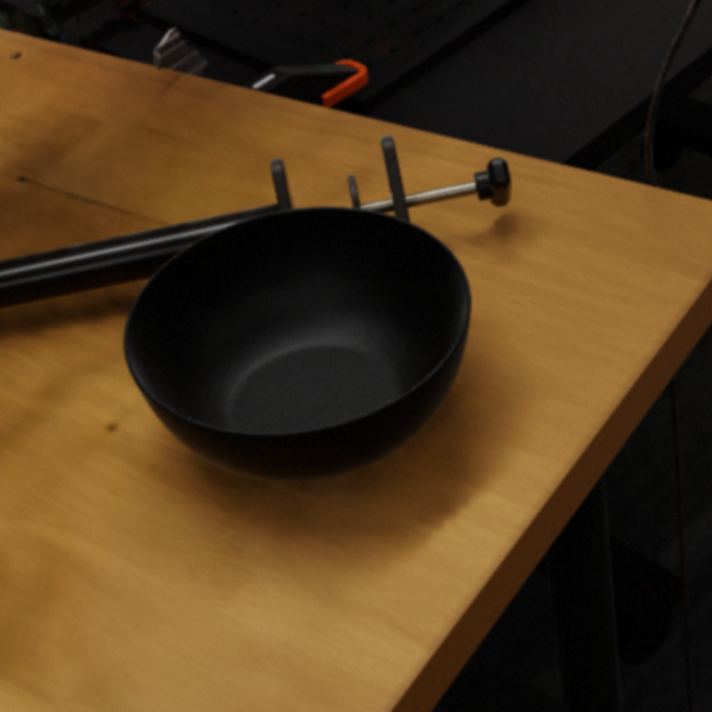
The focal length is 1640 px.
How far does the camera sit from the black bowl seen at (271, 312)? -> 0.876 meters
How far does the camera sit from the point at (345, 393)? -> 0.840 meters
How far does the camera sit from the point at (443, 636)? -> 0.720 meters
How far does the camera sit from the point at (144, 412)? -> 0.862 meters
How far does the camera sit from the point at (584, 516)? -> 1.026 meters
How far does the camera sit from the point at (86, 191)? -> 1.029 meters
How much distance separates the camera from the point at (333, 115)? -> 1.051 meters
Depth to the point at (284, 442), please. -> 0.738 meters
